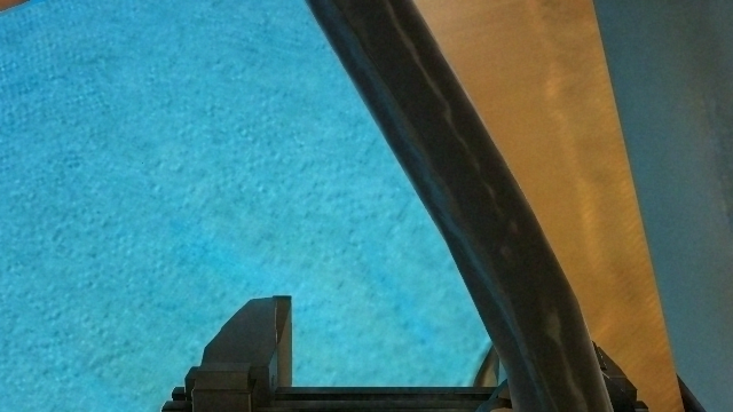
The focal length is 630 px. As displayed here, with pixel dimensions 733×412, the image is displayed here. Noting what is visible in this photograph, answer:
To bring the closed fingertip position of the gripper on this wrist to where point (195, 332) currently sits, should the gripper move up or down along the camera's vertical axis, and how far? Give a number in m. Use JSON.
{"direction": "down", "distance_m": 0.022}

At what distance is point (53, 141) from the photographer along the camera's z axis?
271 millimetres

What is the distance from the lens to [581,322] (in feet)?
0.144

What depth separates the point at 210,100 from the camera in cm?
28.4

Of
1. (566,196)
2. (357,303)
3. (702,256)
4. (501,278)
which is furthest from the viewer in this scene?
(702,256)

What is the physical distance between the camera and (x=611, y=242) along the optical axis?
0.334m

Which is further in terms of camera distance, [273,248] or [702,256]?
[702,256]

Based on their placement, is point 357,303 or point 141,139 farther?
point 357,303

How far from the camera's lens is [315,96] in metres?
0.294

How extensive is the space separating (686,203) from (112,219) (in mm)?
395

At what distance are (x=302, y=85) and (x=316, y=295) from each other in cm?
9.9

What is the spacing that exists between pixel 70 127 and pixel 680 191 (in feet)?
1.347

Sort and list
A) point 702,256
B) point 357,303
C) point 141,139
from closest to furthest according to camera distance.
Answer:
point 141,139, point 357,303, point 702,256

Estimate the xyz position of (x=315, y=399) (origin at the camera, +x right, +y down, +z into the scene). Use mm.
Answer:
(-11, 41, 135)

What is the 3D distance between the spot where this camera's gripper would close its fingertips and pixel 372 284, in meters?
0.130

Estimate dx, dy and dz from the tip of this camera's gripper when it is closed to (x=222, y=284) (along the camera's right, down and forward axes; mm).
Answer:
(-74, 0, 115)

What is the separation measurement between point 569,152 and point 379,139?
0.332 ft

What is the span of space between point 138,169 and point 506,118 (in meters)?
0.177

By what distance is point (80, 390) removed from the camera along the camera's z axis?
28.0cm

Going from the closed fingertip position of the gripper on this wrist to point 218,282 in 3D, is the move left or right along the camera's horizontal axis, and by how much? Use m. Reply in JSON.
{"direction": "left", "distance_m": 0.076}

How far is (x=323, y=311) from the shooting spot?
0.987 feet

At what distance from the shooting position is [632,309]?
339 mm

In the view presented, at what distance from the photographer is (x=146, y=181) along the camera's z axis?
280mm

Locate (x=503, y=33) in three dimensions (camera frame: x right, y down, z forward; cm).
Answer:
(6.8, -8.5, 31.3)

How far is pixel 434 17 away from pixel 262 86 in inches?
3.53

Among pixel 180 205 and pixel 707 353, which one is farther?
pixel 707 353

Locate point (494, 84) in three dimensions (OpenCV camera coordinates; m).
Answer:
(0.063, -0.061, 0.314)
